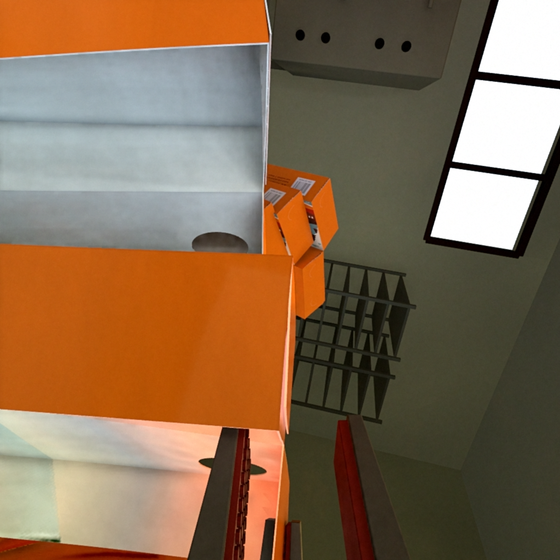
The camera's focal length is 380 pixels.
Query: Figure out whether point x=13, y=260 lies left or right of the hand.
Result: left
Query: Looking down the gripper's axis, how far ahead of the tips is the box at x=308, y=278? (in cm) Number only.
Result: 37.2
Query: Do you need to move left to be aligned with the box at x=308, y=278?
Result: Nope
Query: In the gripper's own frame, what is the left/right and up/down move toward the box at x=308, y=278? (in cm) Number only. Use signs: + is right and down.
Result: (3.4, 13.8)
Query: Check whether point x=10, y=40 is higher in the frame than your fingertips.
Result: Yep
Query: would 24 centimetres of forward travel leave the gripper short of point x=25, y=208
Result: Nope
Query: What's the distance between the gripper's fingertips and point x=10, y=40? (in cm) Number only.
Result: 17.5
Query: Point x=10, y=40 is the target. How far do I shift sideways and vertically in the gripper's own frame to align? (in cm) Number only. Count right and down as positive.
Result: (-10.2, -11.8)
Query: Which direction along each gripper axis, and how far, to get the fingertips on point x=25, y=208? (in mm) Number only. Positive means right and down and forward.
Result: (-159, -34, 143)
